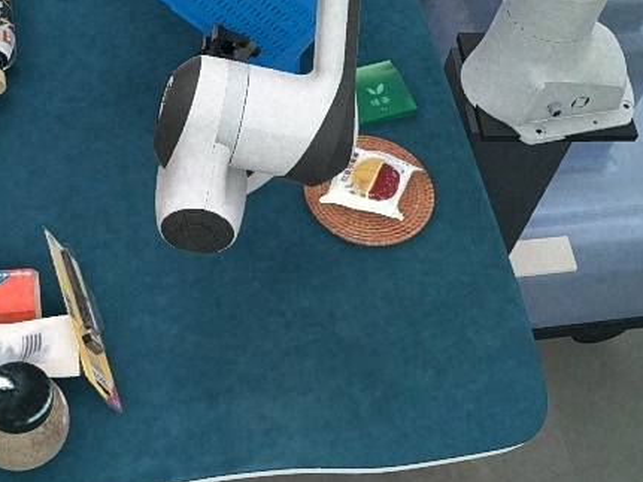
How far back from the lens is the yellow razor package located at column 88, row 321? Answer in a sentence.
In camera coordinates, the yellow razor package located at column 88, row 321 has a depth of 1.18 meters.
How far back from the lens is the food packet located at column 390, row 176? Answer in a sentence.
In camera coordinates, the food packet located at column 390, row 176 has a depth of 1.38 meters.
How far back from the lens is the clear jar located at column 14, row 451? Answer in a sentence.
In camera coordinates, the clear jar located at column 14, row 451 has a depth of 1.10 meters.
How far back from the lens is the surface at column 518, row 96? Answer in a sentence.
In camera coordinates, the surface at column 518, row 96 has a depth of 1.45 meters.
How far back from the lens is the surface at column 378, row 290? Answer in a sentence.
In camera coordinates, the surface at column 378, row 290 has a depth of 1.33 meters.
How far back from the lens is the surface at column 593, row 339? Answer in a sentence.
In camera coordinates, the surface at column 593, row 339 has a depth of 2.26 meters.
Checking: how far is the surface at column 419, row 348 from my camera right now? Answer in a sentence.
The surface at column 419, row 348 is at a depth of 1.30 meters.
